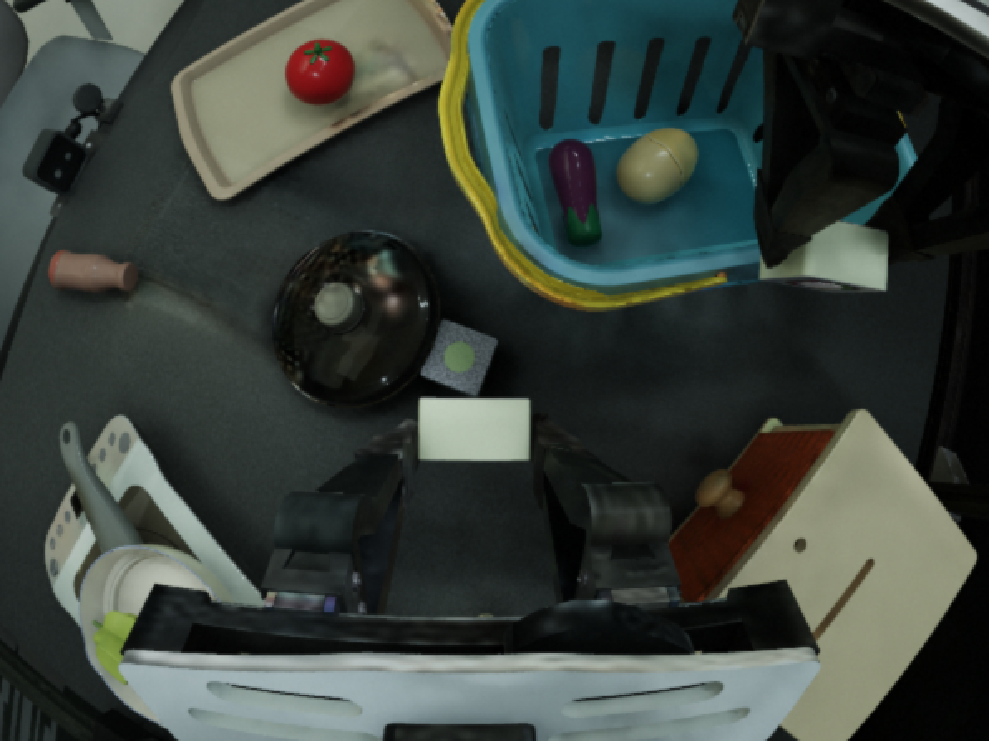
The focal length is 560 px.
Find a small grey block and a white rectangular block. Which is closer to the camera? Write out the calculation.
Small grey block: pixel (448, 365), depth ~ 33.4 cm
White rectangular block: pixel (462, 441), depth ~ 18.4 cm
Depths: 18.4 < 33.4
Closer to the camera: white rectangular block
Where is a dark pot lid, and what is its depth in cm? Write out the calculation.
Position in the image: (342, 353)
Edge pixels: (355, 232), (355, 407)
Size in the image = 407 - 232 = 175 px
Real size ~ 11.2 cm
Distance from the camera = focal length * real size / size in the image = 560 * 11.2 / 175 = 35.8 cm
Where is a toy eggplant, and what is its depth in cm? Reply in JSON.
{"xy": [574, 178], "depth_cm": 34.0}
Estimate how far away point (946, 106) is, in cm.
12.8
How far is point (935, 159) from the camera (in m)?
0.136
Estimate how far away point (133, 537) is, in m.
0.284
